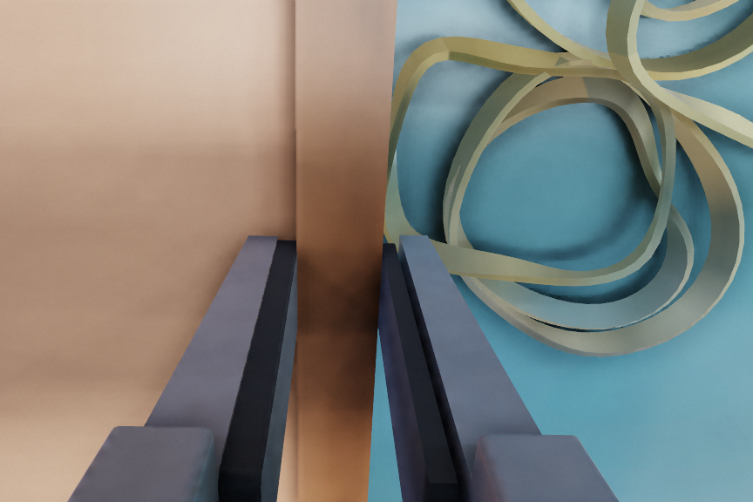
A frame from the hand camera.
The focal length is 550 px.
How much must you move, and which ways, to put your fingers on the beige rubber band at pixel (x=725, y=57) (mm)? Return JSON. Use signs: + is right and down and forward.
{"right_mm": 90, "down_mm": -27, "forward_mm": 61}
